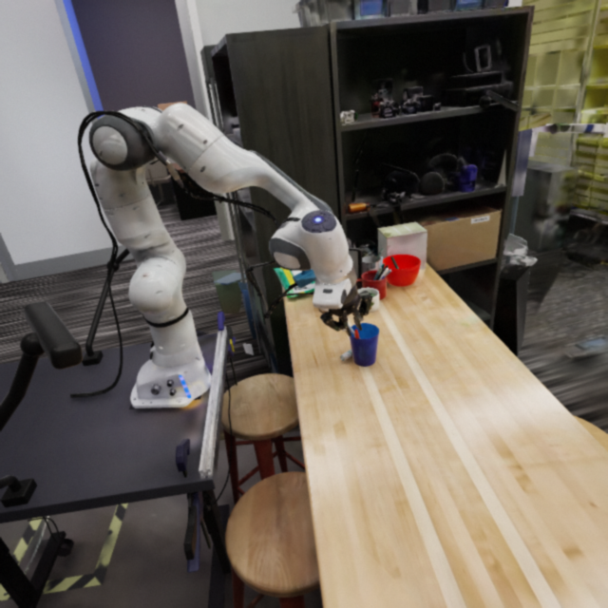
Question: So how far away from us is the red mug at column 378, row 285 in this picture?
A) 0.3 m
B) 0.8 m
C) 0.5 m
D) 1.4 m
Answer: D)

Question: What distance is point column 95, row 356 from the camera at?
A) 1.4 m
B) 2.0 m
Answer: A)

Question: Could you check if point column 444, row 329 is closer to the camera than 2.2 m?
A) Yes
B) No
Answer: A)

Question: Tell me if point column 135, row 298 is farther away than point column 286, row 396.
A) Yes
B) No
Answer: B)

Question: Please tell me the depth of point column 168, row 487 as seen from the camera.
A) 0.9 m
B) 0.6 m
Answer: A)

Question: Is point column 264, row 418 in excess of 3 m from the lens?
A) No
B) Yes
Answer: A)

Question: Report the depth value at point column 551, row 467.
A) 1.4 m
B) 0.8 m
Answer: B)

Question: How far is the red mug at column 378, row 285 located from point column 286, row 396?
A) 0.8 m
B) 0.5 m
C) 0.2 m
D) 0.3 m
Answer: B)

